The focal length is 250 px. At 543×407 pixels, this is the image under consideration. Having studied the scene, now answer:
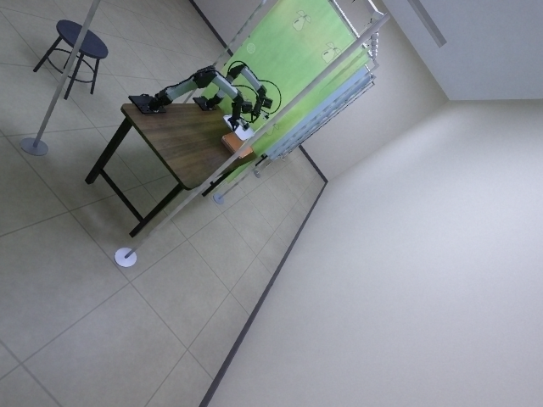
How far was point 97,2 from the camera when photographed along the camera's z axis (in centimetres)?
115.2

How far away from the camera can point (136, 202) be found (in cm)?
202.8

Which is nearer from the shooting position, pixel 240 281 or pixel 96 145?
pixel 96 145

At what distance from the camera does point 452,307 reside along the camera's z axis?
3.391 feet

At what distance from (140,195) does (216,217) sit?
0.773 m

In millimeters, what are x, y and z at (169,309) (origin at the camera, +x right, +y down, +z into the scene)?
(-719, 743, 1780)

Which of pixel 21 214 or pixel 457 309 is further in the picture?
pixel 21 214

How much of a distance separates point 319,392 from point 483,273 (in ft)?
2.852

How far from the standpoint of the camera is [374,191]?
3.014m

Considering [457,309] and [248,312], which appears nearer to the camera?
[457,309]

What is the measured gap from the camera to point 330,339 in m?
1.345

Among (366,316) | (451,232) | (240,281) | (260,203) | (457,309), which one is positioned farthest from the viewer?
(260,203)

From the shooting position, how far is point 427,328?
3.372ft

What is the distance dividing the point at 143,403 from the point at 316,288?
125.7cm

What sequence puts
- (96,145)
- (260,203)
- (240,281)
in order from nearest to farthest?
(96,145), (240,281), (260,203)

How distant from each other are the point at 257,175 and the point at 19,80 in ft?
8.292

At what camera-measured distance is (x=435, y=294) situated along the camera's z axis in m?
1.144

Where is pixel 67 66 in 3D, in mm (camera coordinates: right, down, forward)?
(-1074, -721, 1333)

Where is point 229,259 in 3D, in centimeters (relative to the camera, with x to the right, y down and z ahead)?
(-40.7, 53.8, 245.3)

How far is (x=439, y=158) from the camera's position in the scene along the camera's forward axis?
8.298ft

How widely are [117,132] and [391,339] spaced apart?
183.9 centimetres

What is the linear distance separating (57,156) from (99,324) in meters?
1.180

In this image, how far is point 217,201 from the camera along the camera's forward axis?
108.32 inches
